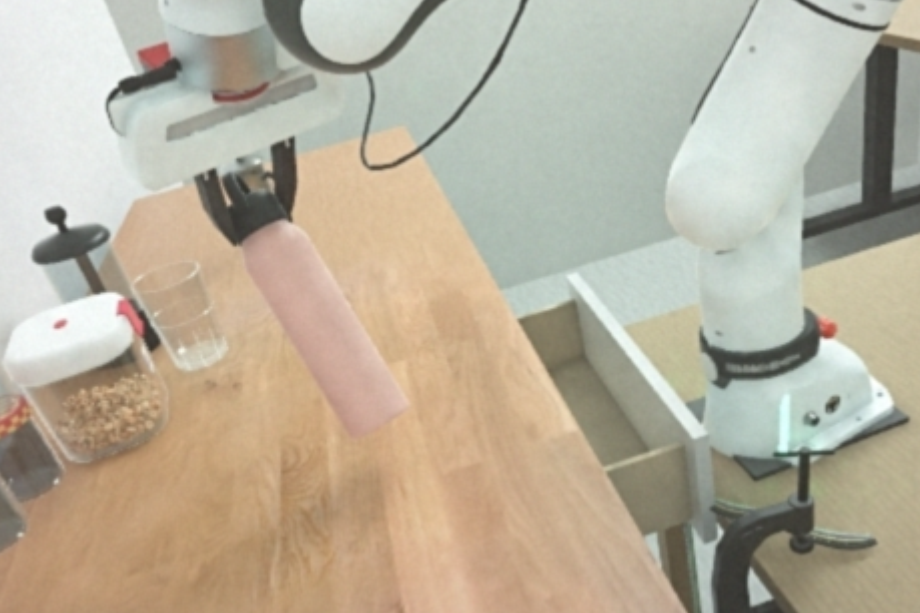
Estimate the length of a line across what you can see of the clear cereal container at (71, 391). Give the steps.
Physical size ≈ 19.1 cm
Edge pixels: (59, 306), (113, 452)
Apparent size = √((113 − 59)² + (452 − 306)²) = 156 px
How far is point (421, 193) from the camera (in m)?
1.53
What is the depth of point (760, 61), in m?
0.73
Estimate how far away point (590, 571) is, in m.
0.67
